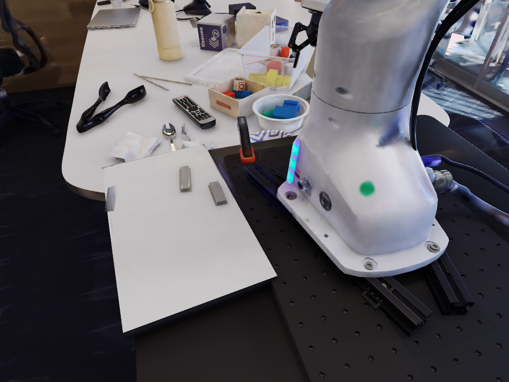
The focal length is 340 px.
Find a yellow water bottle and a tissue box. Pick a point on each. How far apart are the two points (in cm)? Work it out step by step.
Yellow water bottle: pixel (170, 50), depth ≈ 133.3 cm
Tissue box: pixel (215, 33), depth ≈ 138.5 cm
Offset across the image ≈ 19.5 cm
Depth offset = 138.5 − 133.3 = 5.2 cm
Distance = √(offset across the image² + depth offset²) = √(19.5² + 5.2²) = 20.2 cm
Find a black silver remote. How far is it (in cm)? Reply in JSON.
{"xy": [203, 119], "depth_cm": 95.3}
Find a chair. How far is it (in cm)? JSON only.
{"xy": [6, 3], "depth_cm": 191.4}
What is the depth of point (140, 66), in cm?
132.3
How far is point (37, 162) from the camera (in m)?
2.14
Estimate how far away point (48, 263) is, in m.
1.54
